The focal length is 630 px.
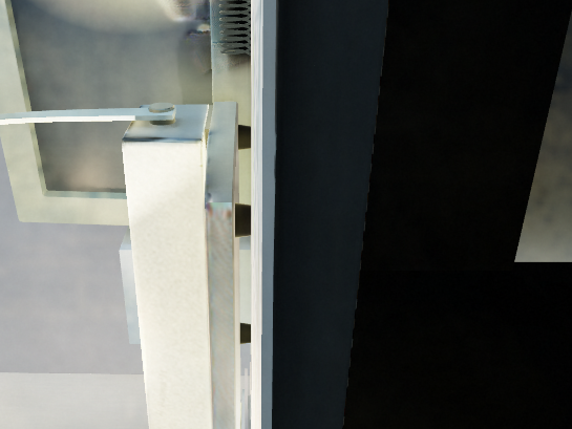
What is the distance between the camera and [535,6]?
91.9cm

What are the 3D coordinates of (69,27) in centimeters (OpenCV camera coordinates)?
(-22.2, -19.2, 64.1)

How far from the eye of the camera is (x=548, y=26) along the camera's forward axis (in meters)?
0.932

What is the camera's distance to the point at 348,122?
0.368ft

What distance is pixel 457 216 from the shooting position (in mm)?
1058

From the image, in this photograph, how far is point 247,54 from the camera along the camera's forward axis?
2.093 ft

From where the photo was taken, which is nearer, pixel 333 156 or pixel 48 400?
pixel 333 156

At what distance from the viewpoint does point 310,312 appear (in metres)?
0.132

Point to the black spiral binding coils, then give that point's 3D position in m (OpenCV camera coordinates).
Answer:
[236, 13], at (-0.046, -0.185, 0.587)

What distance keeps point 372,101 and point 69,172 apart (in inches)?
26.32

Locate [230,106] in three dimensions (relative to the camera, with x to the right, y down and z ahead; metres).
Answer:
(-0.055, -0.106, 0.622)

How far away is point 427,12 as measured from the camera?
91.3cm

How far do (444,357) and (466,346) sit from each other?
0.044 m

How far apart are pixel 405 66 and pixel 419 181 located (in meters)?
0.187

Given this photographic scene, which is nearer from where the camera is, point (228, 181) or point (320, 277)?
point (320, 277)

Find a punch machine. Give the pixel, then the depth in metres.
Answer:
(176, 174), 0.549 metres

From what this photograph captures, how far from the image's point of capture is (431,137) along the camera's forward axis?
0.995m

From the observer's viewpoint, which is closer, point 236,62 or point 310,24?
point 310,24
